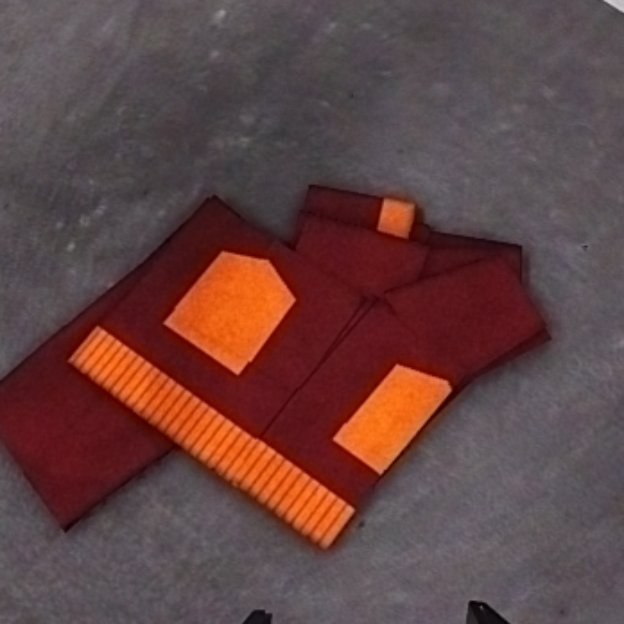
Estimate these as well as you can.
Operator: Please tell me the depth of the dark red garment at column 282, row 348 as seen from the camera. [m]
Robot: Around 0.474 metres.
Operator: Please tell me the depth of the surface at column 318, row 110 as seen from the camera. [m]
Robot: Around 0.567 metres.
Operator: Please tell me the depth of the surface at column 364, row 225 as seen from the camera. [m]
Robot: Around 0.509 metres.
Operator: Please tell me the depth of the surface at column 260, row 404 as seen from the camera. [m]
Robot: Around 0.461 metres.
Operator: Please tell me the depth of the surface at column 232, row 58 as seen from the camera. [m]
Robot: Around 0.592 metres.
